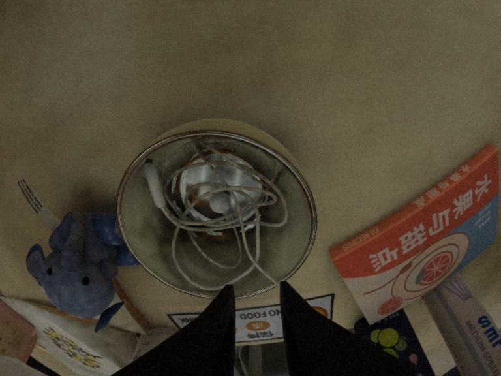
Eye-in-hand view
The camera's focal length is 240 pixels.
Current distance from fingertips to pixel (131, 53)? A rough figure will do. 17 centimetres
Current distance from fingertips to pixel (400, 124)? A rough figure will do. 16 centimetres
Current distance from fingertips to the blue plush toy seen at (66, 283)? A rough figure will do. 14 centimetres
Current distance from fingertips to the white wired earphones seen at (156, 188)? A rough figure will do. 8 centimetres
Current distance from fingertips to pixel (473, 119)? A rough figure will do. 24 centimetres
